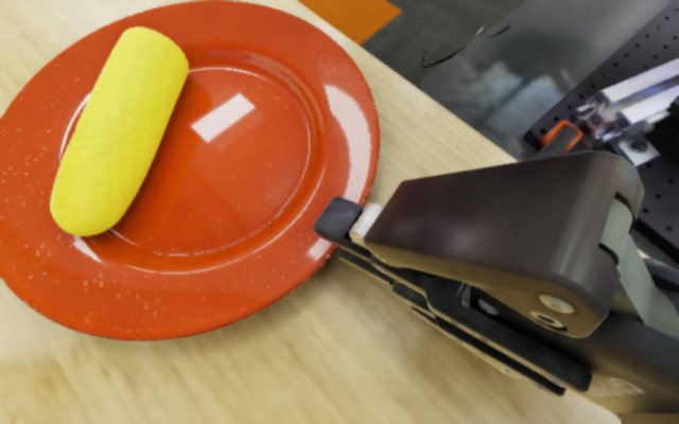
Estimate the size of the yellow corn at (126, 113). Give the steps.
True span ≈ 14.3 cm
Opposite edges: (74, 235), (162, 33)
Span in the image = √((162 - 74)² + (235 - 33)²) = 220 px
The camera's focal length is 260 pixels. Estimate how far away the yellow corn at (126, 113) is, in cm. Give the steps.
Distance from the camera = focal length × true span / span in the image = 260 × 14.3 / 220 = 16.9 cm
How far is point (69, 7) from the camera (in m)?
0.25
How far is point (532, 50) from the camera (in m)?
0.36
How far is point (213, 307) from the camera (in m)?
0.14
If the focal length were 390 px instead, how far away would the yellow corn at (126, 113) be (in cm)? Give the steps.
Distance from the camera = focal length × true span / span in the image = 390 × 14.3 / 220 = 25.4 cm
